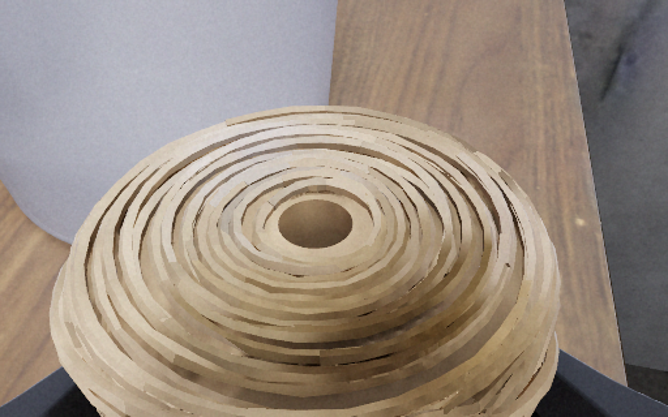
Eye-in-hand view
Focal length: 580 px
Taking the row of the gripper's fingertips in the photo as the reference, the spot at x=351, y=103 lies above it.
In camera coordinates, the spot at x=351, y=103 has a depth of 28.9cm.
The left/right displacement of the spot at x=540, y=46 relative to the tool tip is 13.5cm to the right.
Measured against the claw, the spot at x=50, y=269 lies left.
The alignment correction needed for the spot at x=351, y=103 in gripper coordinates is 2.2cm to the right and 1.0cm down.
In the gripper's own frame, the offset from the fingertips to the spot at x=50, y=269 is 9.7cm to the left, 4.1cm down and 9.2cm forward.
